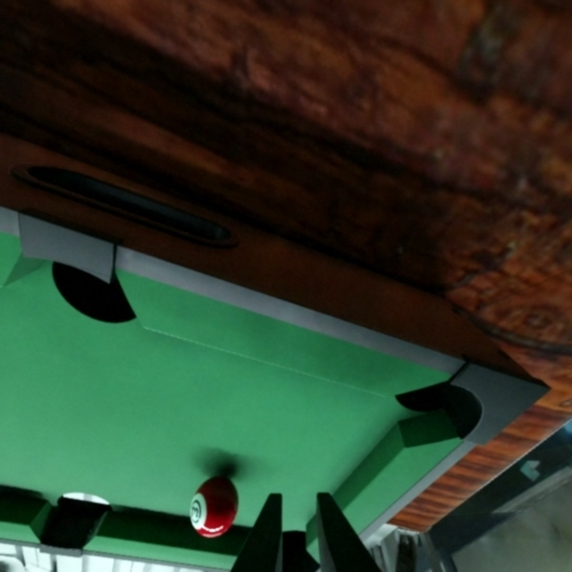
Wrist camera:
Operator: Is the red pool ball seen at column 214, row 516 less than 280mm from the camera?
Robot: yes
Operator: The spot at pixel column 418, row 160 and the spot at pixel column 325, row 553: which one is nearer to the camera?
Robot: spot at pixel column 325, row 553
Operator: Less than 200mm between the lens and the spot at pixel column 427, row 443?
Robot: yes
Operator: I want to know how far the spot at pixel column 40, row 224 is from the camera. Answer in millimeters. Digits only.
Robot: 70
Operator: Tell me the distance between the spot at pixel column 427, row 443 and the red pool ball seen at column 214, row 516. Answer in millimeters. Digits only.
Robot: 110
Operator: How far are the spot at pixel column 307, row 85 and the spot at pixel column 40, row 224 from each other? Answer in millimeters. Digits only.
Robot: 114
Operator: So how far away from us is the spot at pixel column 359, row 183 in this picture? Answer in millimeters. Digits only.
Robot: 133
